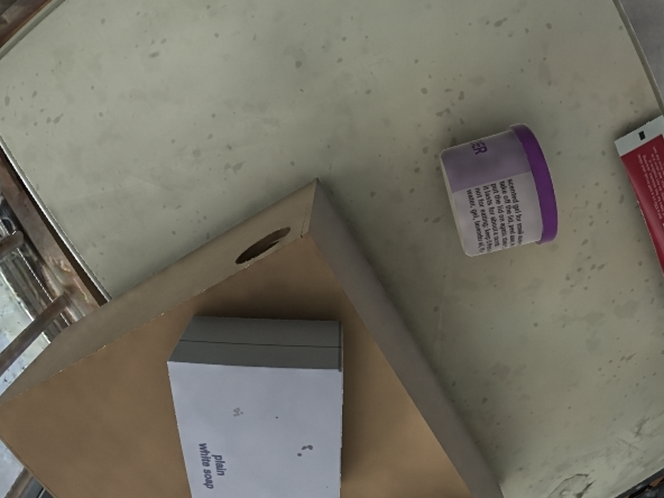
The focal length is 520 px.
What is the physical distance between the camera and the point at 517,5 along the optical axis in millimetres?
247

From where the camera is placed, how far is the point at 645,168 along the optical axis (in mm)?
267

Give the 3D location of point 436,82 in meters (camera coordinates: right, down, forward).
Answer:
(0.056, -0.088, 0.263)

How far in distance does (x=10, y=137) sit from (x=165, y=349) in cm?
18.6

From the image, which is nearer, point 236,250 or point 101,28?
point 236,250

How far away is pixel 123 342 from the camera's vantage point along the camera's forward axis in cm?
19.9

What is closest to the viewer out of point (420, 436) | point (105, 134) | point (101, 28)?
point (420, 436)

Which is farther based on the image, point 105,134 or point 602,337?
point 602,337

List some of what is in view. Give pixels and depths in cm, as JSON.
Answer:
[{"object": "small carton", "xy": [280, 423], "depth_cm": 16.9}, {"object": "purple lidded air freshener tub", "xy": [481, 211], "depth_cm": 22.9}]

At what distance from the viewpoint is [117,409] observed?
8.30 inches

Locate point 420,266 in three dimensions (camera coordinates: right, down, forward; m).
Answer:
(0.051, 0.010, 0.299)

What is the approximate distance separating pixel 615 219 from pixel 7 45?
0.391 m

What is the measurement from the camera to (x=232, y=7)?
0.250m

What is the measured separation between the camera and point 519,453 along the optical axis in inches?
13.79

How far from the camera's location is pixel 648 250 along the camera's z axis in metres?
0.295

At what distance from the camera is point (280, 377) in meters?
0.162

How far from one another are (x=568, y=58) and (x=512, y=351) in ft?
0.604

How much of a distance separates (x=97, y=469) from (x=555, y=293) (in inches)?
11.04
